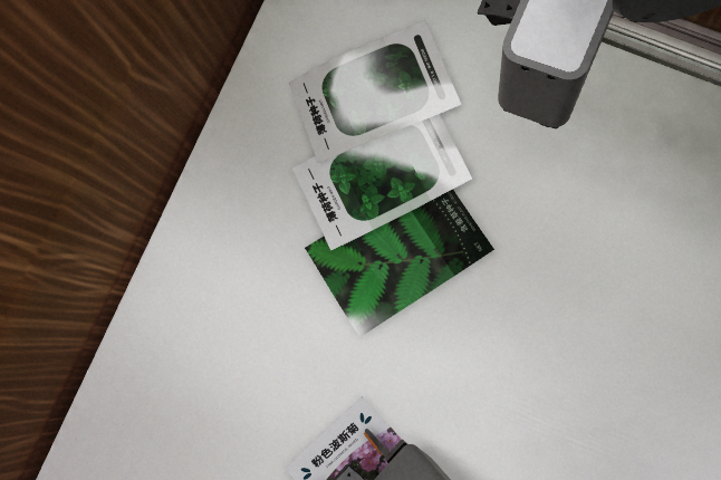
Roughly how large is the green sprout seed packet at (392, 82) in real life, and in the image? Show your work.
Actual span: about 17.0 cm
Edges: (302, 119), (442, 62)
Span in pixels = sqrt((442 - 302)^2 + (119 - 62)^2) = 151 px
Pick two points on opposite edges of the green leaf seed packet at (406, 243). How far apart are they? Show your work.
Actual span: about 17.4 cm
Edges: (331, 293), (465, 206)
Span in pixels = sqrt((465 - 331)^2 + (293 - 206)^2) = 160 px
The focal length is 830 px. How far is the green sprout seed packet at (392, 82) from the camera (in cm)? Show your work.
Depth = focal length * actual span / span in pixels = 830 * 17.0 / 151 = 93.4 cm
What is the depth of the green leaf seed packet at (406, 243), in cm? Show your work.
Depth = focal length * actual span / span in pixels = 830 * 17.4 / 160 = 90.3 cm
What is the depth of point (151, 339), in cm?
93.6
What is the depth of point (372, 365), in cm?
90.0
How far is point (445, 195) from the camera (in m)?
0.908
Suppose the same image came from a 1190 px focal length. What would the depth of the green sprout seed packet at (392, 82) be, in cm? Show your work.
Depth = focal length * actual span / span in pixels = 1190 * 17.0 / 151 = 134.0 cm
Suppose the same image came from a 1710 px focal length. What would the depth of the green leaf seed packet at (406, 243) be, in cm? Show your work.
Depth = focal length * actual span / span in pixels = 1710 * 17.4 / 160 = 186.0 cm
